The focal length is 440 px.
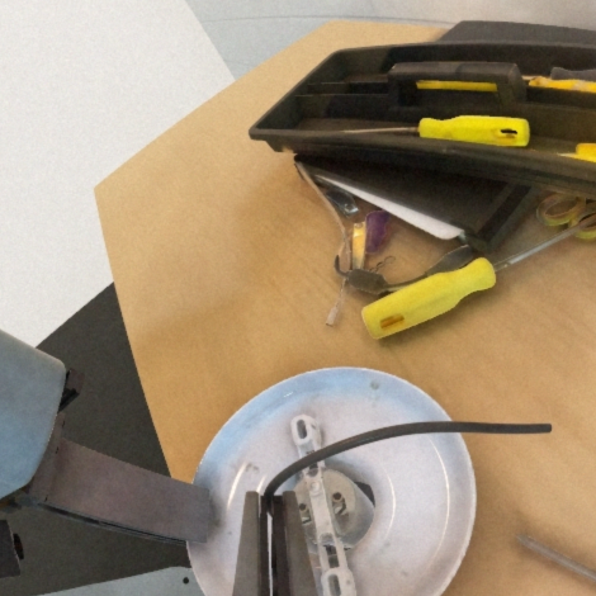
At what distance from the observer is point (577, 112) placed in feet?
0.81

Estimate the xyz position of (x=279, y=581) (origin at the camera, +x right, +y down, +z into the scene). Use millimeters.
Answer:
(-3, 70, 94)

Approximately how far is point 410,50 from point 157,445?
1250 millimetres

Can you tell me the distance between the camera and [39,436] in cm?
10.4

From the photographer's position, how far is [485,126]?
287mm

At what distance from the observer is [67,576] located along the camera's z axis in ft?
3.48

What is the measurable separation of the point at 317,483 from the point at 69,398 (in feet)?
0.40

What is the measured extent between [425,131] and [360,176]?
6.6cm

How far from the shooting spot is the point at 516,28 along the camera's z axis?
15.95 inches

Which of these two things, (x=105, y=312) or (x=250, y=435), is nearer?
(x=250, y=435)

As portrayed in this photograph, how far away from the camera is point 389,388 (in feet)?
0.71

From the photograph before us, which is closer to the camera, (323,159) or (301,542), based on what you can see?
(301,542)

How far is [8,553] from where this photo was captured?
0.404 ft

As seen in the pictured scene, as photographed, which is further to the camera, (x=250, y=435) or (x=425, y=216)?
(x=425, y=216)

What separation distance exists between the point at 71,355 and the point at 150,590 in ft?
4.54

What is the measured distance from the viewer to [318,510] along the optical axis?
190 millimetres

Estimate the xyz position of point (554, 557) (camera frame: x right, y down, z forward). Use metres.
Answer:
(0.121, 0.121, 0.158)
